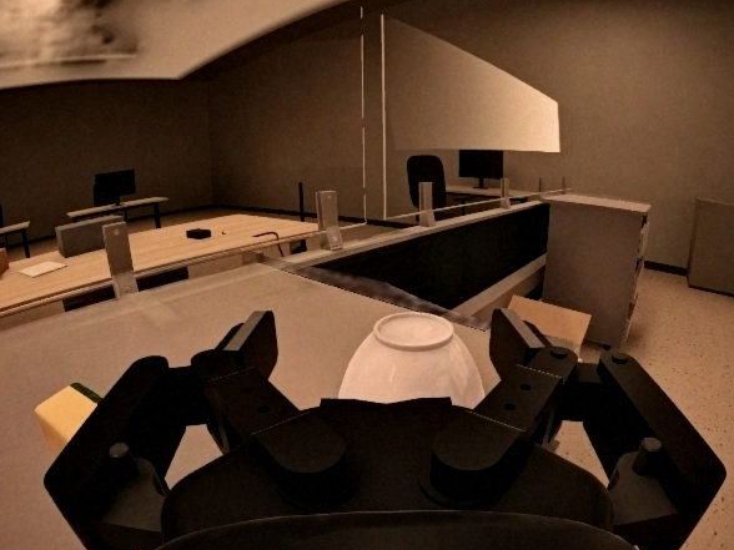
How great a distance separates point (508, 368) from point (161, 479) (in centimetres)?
11.3

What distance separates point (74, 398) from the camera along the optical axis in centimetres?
13.3

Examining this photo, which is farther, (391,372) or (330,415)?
(391,372)

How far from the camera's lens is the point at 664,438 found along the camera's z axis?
0.197 feet

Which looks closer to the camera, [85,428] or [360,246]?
[85,428]

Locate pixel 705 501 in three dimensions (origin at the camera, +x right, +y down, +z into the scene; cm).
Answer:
(6.4, 4.4, 4.5)

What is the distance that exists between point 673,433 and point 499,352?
0.076 m

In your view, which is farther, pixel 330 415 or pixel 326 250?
pixel 326 250

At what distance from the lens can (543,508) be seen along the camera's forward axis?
5.2 cm

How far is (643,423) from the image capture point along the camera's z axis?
6.8cm

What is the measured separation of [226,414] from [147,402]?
0.026 m

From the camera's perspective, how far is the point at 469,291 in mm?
1756

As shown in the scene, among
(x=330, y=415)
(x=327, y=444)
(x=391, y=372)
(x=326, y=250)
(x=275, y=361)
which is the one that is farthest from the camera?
(x=326, y=250)

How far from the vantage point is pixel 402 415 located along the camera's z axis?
8.1 cm

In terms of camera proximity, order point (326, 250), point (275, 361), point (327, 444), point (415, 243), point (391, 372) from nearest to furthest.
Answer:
point (327, 444)
point (275, 361)
point (391, 372)
point (326, 250)
point (415, 243)

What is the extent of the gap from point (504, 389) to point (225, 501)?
60 mm

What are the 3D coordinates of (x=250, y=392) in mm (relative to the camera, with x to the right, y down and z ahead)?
(-26, 26, 80)

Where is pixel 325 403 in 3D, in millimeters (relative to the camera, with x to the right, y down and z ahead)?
(-10, 30, 88)

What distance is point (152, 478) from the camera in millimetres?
66

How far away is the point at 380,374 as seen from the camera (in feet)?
0.923

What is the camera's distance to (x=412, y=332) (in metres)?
0.309

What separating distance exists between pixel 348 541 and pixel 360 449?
0.048 meters

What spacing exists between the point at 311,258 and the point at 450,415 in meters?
0.926
